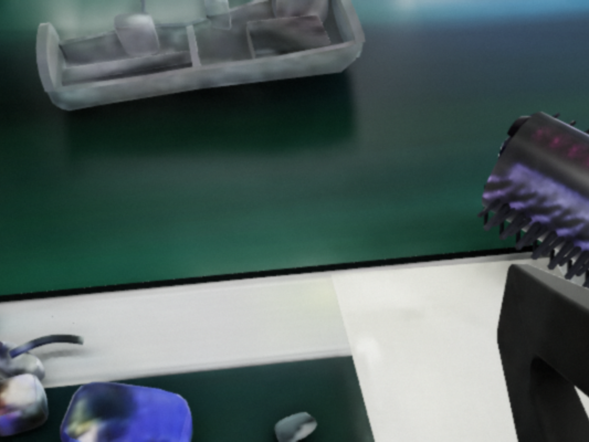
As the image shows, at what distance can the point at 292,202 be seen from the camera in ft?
1.462

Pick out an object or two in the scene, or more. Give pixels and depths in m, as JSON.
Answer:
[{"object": "small grey scrap", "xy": [288, 430], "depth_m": 0.293}]

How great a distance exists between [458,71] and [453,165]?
110 millimetres

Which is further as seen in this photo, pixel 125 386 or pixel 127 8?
pixel 127 8

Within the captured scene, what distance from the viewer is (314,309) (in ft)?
1.141

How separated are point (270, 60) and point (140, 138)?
0.346 feet

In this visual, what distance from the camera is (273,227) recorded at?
0.431 meters

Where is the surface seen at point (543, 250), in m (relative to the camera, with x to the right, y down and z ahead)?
(0.116, 0.014, 0.326)

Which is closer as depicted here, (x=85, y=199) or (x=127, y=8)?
(x=85, y=199)

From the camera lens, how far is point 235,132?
49.3 centimetres

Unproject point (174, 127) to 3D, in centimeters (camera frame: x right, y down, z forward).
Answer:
(-8.6, -6.7, 49.7)

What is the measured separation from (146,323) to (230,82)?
8.54 inches

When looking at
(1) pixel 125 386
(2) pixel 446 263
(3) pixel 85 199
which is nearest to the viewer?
(1) pixel 125 386

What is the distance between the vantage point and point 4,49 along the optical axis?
22.19 inches

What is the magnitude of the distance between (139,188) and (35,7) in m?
0.258

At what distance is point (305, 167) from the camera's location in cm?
46.8

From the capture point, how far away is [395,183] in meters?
0.458

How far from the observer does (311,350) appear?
33.2cm
